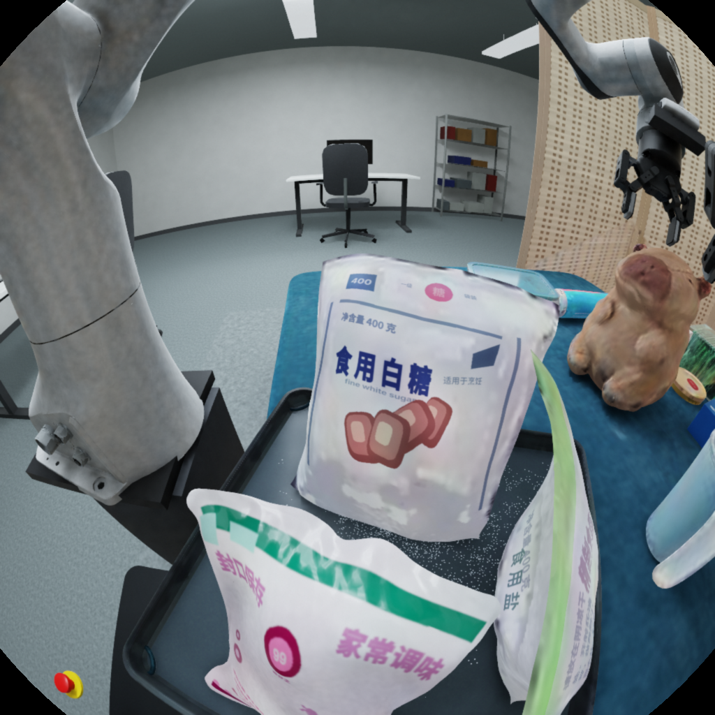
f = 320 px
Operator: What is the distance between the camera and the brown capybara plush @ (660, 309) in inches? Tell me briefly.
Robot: Estimated at 8.6 inches.
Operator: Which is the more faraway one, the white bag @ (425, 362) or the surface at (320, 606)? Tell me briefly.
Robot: I think the white bag @ (425, 362).
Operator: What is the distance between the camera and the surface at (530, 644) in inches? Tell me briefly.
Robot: Close to 2.9 inches.
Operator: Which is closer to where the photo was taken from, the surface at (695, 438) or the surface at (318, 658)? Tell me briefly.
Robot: The surface at (318, 658) sits closer.
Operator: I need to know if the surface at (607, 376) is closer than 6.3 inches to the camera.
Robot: No
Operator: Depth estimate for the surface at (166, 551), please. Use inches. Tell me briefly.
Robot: The depth is 12.4 inches.
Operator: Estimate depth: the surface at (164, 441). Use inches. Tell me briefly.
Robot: Around 9.0 inches.
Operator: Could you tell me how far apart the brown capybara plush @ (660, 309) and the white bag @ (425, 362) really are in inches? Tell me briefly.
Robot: About 11.3 inches, straight-line.
